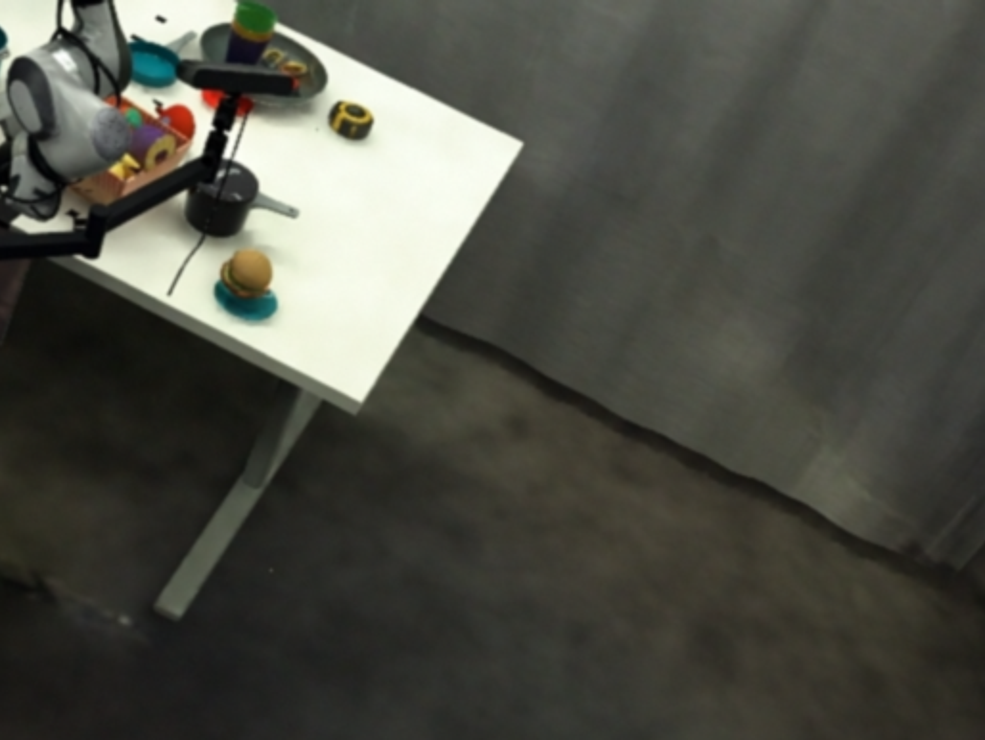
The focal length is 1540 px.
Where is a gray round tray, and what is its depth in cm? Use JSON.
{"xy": [311, 85], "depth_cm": 288.8}
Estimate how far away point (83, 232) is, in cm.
200.7
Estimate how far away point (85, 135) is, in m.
1.971
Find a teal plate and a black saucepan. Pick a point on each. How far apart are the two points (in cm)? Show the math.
Teal plate: at (259, 309), depth ~ 239.7 cm
Black saucepan: at (223, 219), depth ~ 245.5 cm
Gap in the image plane ~ 16.0 cm
Depth gap = 245.5 - 239.7 = 5.8 cm
Total distance = sqrt(gap in the image plane**2 + depth gap**2) = sqrt(16.0**2 + 5.8**2) = 17.0 cm
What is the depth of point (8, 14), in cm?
277.1
